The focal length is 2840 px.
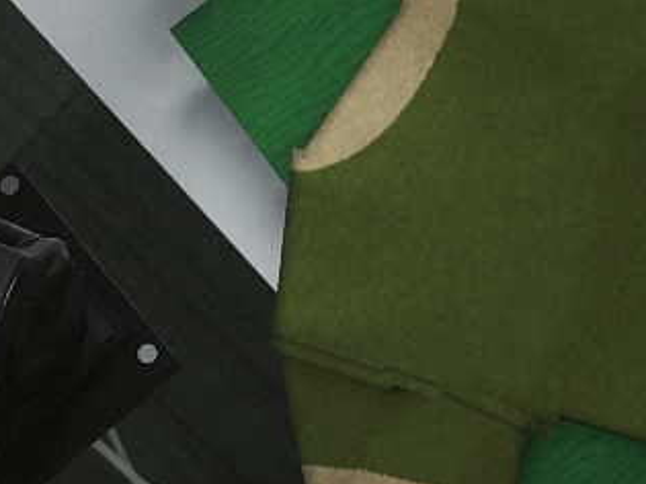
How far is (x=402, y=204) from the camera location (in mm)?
1232

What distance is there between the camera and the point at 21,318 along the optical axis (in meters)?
1.136

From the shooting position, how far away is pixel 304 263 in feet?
4.052

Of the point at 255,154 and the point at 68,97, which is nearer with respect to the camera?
the point at 255,154

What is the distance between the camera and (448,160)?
4.045ft

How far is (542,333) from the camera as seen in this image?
121.0 cm

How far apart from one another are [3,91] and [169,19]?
0.821 meters

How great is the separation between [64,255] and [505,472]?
20.9cm

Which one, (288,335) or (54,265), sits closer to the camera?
(54,265)

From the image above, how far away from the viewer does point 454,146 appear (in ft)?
4.047

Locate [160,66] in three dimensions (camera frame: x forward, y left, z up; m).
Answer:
(1.349, 0.077, 0.083)

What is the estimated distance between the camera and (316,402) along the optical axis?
4.063 feet

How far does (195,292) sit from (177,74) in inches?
29.98

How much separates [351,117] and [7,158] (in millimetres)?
935

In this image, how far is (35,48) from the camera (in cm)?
215.9

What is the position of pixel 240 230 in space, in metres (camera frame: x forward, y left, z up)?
(1.326, 0.038, 0.005)

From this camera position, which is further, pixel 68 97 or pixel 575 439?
pixel 68 97
